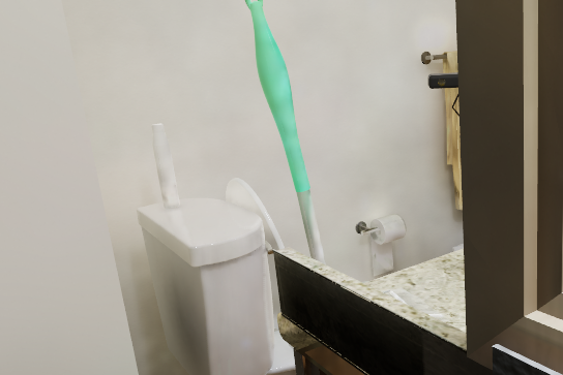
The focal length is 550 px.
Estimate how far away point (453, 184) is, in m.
2.37
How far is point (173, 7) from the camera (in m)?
1.60
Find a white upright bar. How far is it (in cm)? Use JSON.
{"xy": [161, 138], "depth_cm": 134.6}
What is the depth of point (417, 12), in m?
2.10
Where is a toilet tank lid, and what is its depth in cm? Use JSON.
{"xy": [243, 230], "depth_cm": 114.3}
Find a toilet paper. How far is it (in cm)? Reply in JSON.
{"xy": [398, 229], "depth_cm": 208.7}
